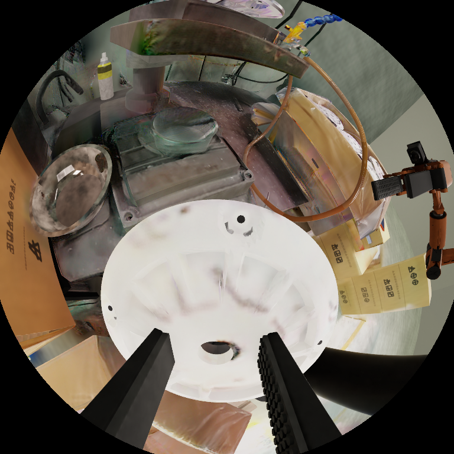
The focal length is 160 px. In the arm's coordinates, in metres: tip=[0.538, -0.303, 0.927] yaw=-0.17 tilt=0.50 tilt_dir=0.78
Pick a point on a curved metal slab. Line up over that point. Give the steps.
Curved metal slab: pixel (287, 61)
Where the gripper would land: (179, 292)
Error right in the image ≈ 0.059 m
Error up in the image ≈ 0.254 m
Image right, in the arm's axes = (cos(yaw), sin(yaw)) = (cos(-0.17), sin(-0.17)) = (0.986, -0.169)
Image up, in the arm's axes = (-sin(yaw), cos(yaw)) = (0.169, 0.986)
Move = error right × image right + error up × image up = 0.059 × (0.986, -0.169) + 0.254 × (0.169, 0.986) = (0.101, 0.240) m
New position = tip + move = (0.538, -0.303) + (0.101, 0.240) = (0.639, -0.063) m
Distance to move = √(0.101² + 0.240²) = 0.260 m
Lined up to begin with (within 0.02 m)? 0.260 ≥ 0.02, so no
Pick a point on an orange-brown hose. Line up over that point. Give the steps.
Orange-brown hose: pixel (354, 193)
Where the gripper would land: (179, 292)
Error right in the image ≈ 0.224 m
Error up in the image ≈ 0.152 m
Image right, in the arm's axes = (cos(yaw), sin(yaw)) = (cos(-0.17), sin(-0.17)) = (0.986, -0.169)
Image up, in the arm's axes = (-sin(yaw), cos(yaw)) = (0.169, 0.986)
Move = error right × image right + error up × image up = 0.224 × (0.986, -0.169) + 0.152 × (0.169, 0.986) = (0.247, 0.112) m
New position = tip + move = (0.538, -0.303) + (0.247, 0.112) = (0.785, -0.191) m
Distance to move = √(0.247² + 0.112²) = 0.271 m
Lined up to begin with (within 0.02 m)? 0.271 ≥ 0.02, so no
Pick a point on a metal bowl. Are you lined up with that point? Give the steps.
Metal bowl: pixel (65, 206)
Where the gripper would land: (179, 292)
Error right in the image ≈ -0.307 m
Error up in the image ≈ 0.161 m
Image right, in the arm's axes = (cos(yaw), sin(yaw)) = (cos(-0.17), sin(-0.17)) = (0.986, -0.169)
Image up, in the arm's axes = (-sin(yaw), cos(yaw)) = (0.169, 0.986)
Move = error right × image right + error up × image up = -0.307 × (0.986, -0.169) + 0.161 × (0.169, 0.986) = (-0.275, 0.211) m
New position = tip + move = (0.538, -0.303) + (-0.275, 0.211) = (0.263, -0.092) m
Distance to move = √((-0.275)² + 0.211²) = 0.347 m
Lined up (within 0.02 m)? 0.347 ≥ 0.02, so no
